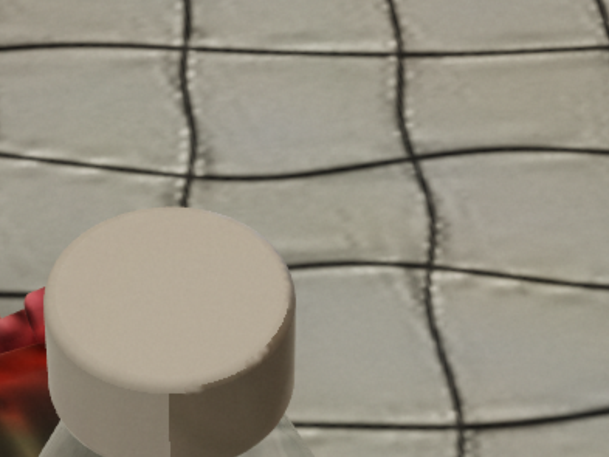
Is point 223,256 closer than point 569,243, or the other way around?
point 223,256

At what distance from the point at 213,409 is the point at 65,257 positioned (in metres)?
0.028

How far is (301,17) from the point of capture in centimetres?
79.9

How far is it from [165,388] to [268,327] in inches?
0.61

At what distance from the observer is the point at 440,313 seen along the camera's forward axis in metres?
0.730

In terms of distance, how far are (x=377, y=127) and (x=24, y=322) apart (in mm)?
117

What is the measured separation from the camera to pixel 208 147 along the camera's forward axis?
767 millimetres

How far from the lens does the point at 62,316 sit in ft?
1.362

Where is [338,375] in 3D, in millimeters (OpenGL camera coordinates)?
(7, -31, -718)

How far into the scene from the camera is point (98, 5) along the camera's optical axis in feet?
2.624

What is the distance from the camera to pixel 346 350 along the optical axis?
2.371 feet

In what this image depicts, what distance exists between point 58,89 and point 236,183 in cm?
5.1

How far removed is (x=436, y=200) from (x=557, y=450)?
0.250 feet

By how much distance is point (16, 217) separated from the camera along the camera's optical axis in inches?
29.56

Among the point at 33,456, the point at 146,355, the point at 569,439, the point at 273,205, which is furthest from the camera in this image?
the point at 273,205

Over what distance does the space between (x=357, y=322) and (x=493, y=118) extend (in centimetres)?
7.1

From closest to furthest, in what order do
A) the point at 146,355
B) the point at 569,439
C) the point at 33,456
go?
the point at 146,355 < the point at 33,456 < the point at 569,439

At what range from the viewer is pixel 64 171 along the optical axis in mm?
761

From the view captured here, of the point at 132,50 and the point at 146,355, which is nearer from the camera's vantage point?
the point at 146,355

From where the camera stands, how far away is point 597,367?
2.363 feet

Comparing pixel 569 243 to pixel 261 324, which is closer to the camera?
pixel 261 324

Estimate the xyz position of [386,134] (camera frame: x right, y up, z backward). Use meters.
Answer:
(0.019, 0.021, -0.770)

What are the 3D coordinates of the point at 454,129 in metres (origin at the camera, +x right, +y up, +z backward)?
(0.034, 0.022, -0.771)
